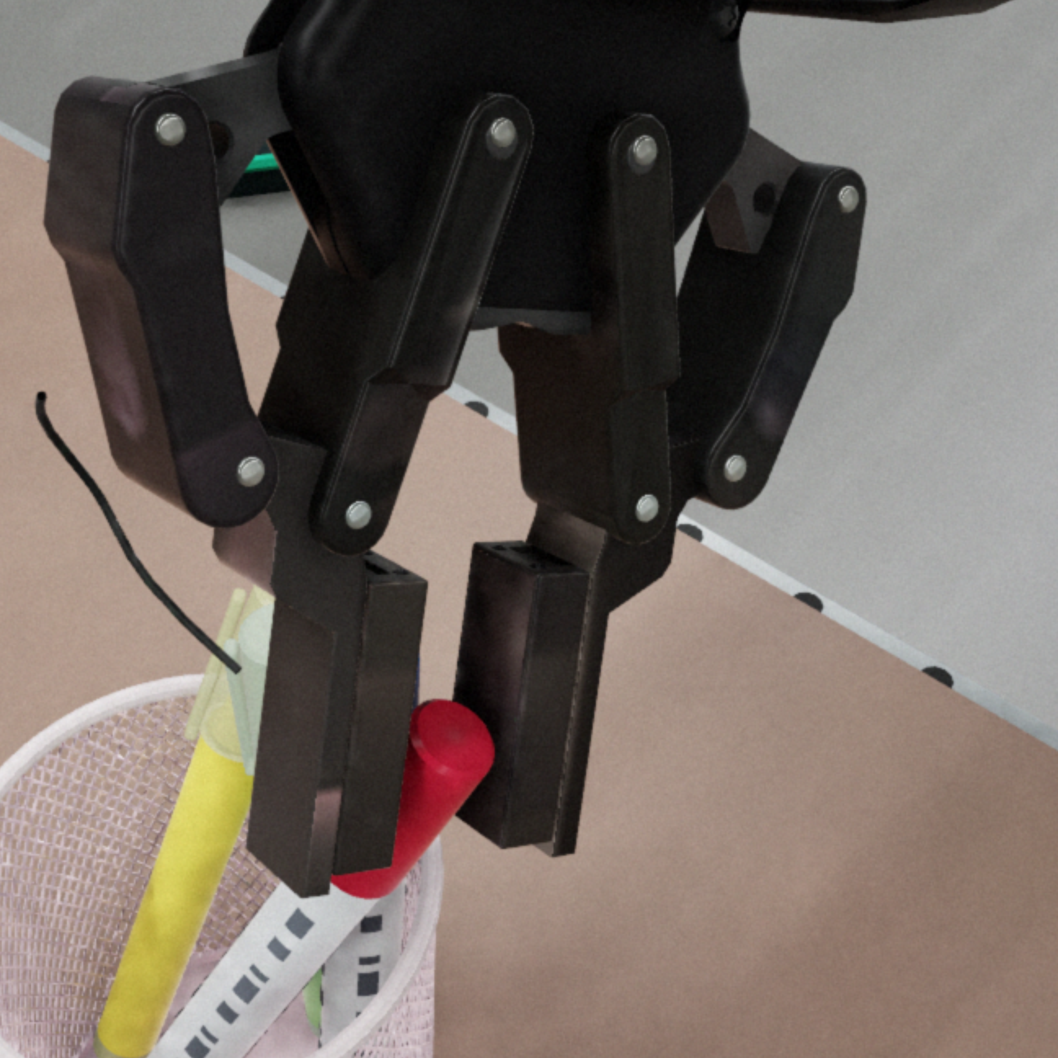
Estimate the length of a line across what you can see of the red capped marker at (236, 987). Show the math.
Actual size ≈ 1.5 cm
Opposite edges: (214, 968), (275, 1020)
Apparent size = sqrt((275 - 214)^2 + (1020 - 968)^2) = 80 px
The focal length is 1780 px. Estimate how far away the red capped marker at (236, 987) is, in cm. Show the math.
Depth = focal length * actual size / apparent size = 1780 * 1.5 / 80 = 33.4 cm
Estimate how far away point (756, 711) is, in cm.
45.6
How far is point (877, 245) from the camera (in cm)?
175.5
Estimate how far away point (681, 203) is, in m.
0.28
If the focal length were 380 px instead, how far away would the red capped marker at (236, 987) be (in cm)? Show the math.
Depth = focal length * actual size / apparent size = 380 * 1.5 / 80 = 7.1 cm
